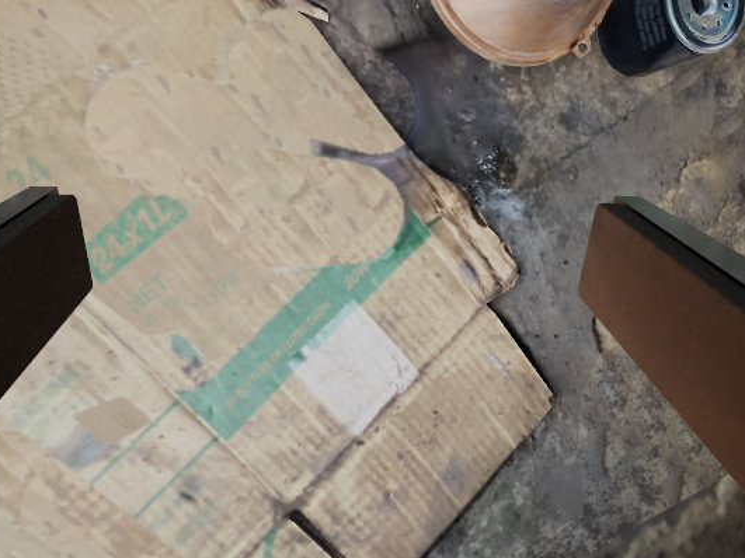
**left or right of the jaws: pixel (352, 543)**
right

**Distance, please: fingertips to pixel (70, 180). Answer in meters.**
0.272 meters

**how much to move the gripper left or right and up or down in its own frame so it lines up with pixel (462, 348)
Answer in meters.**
0.088 meters right, then 0.180 meters down

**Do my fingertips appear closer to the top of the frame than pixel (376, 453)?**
yes

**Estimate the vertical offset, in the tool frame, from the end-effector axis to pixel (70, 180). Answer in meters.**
0.054 meters down

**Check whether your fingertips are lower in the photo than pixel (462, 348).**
no

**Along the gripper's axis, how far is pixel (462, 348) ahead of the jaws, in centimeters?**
24.8 centimeters

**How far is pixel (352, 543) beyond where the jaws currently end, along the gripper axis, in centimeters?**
17.8 centimeters

